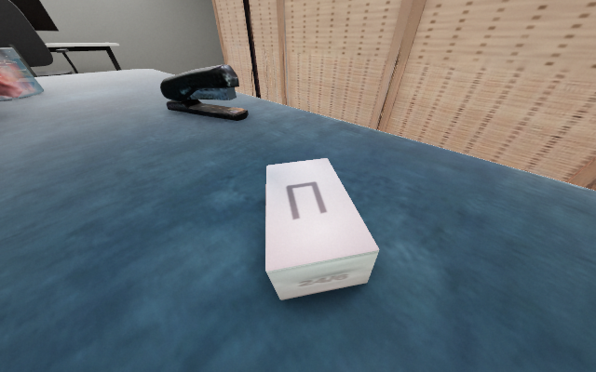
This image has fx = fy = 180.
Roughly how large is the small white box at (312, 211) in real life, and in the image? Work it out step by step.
Physical size ≈ 6.0 cm
Opposite edges: (302, 161), (328, 291)
Size in the image = √((328 − 302)² + (291 − 161)²) = 133 px
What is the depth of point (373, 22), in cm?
53.5
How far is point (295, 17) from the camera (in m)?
0.67
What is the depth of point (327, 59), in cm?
67.0
